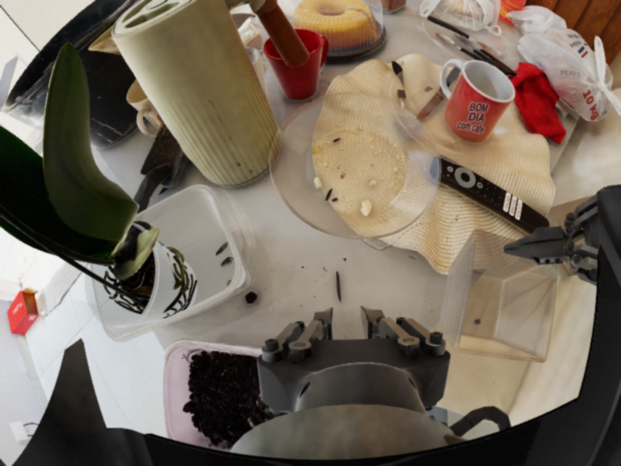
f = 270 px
Question: How far apart sideways are the gripper tips and the spot at pixel [223, 406], and in what direction, in centimeters? A rough figure will do. Reply in plain English.
Answer: The left-right offset of the spot at pixel [223, 406] with respect to the end effector is 13 cm left.

Question: How far apart sideways are the gripper tips and the spot at pixel [178, 279], and in what direction, in centimeters? A rough figure will do. Reply in plain English.
Answer: The left-right offset of the spot at pixel [178, 279] with respect to the end effector is 18 cm left.

Question: How far apart sideways are the gripper tips and the spot at pixel [484, 192], and in what direction, in centimeters? A rough figure will do. Reply in plain English.
Answer: The left-right offset of the spot at pixel [484, 192] with respect to the end effector is 20 cm right.

Question: the move, not forward, that aims the claw at the clear plate at [349, 116], in centimeters? A rough figure will do. Reply in plain English.
Answer: Lining the jaws up with the clear plate at [349, 116] requires a translation of 1 cm right and 24 cm up.

Question: depth from camera for the clear plate at [349, 116]
(in centimeters) A rough figure will do. Reply in plain English.
Answer: The camera sees the clear plate at [349, 116] at a depth of 38 cm.

